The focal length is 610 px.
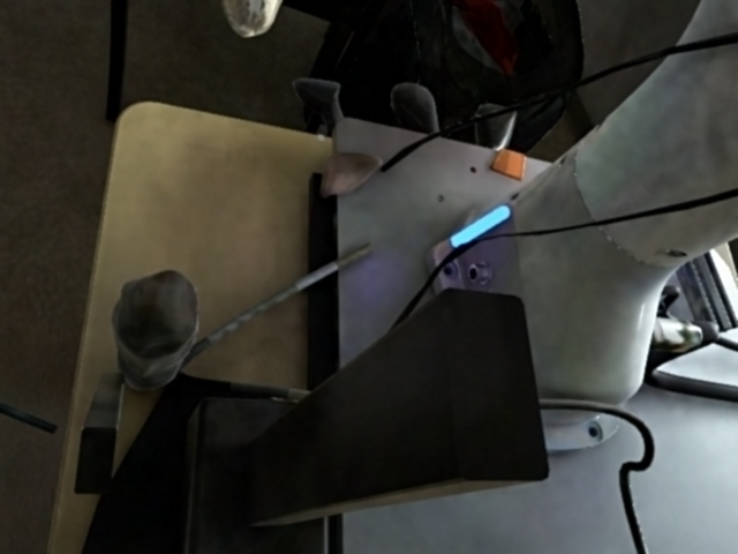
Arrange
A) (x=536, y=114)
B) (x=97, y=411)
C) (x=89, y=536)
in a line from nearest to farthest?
(x=97, y=411) < (x=89, y=536) < (x=536, y=114)

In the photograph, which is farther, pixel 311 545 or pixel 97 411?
pixel 311 545

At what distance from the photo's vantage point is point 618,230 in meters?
0.381

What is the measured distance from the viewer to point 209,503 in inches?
13.36

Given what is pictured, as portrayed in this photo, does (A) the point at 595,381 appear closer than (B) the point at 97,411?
No

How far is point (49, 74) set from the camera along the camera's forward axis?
1290mm

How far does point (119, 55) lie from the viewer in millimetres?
1167

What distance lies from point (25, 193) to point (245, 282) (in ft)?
3.002

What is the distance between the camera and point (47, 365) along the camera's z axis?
107.9 centimetres

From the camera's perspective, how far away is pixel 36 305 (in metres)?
1.109

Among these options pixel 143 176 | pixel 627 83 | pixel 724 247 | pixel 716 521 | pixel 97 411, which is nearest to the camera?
pixel 97 411

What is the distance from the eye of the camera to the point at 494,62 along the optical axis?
1.150 m

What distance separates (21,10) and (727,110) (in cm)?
146.8

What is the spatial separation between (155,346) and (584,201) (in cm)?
27.5

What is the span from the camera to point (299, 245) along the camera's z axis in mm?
511

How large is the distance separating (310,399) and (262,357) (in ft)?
0.747

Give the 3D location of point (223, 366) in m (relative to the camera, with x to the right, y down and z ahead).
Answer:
(-0.108, 0.066, 0.449)

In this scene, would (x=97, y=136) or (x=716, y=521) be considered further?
(x=97, y=136)

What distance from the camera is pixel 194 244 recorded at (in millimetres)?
477

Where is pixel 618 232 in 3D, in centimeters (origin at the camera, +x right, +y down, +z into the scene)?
(15.7, -2.8, 38.2)

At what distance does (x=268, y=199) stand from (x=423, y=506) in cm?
27.5

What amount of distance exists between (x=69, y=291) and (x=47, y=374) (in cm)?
16.0

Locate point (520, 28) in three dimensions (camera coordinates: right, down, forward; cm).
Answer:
(31.4, -51.4, 125.4)
